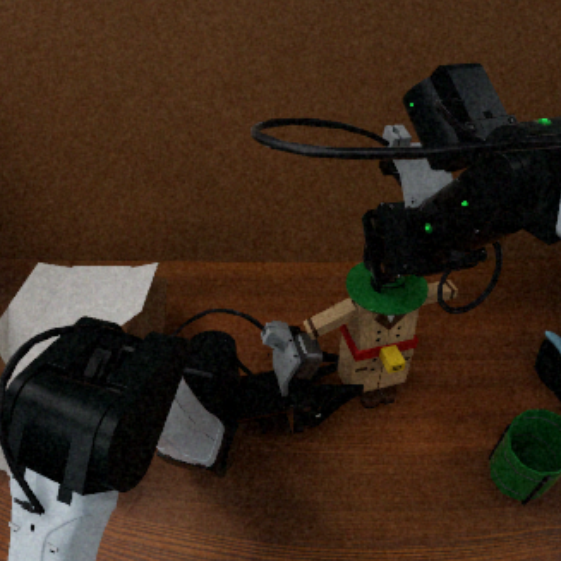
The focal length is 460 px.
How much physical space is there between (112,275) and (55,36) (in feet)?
1.315

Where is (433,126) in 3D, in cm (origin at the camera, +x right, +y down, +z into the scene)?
(11.0, -10.9, 30.1)

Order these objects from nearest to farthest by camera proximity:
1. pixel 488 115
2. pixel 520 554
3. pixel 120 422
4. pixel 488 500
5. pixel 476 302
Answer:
pixel 120 422 < pixel 488 115 < pixel 476 302 < pixel 520 554 < pixel 488 500

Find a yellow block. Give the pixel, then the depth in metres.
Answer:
[392,349], 0.526 metres

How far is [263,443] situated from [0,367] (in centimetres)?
45.9

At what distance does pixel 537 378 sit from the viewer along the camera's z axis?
23.46 inches

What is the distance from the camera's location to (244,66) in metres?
0.618

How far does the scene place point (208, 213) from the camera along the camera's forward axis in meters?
0.793

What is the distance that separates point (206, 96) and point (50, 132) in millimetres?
299

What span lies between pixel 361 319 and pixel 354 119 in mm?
330

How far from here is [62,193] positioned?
0.784 meters

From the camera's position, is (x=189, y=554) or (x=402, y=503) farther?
(x=402, y=503)

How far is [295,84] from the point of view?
633 millimetres

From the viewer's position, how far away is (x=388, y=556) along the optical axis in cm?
43.4

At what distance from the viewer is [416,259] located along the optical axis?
38.2cm

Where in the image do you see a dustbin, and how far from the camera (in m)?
(522, 443), 0.508 m

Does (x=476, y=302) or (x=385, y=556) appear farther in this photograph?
(x=385, y=556)

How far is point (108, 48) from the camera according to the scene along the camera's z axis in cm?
60.5

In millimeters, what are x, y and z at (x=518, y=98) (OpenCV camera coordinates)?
(379, -277, 611)
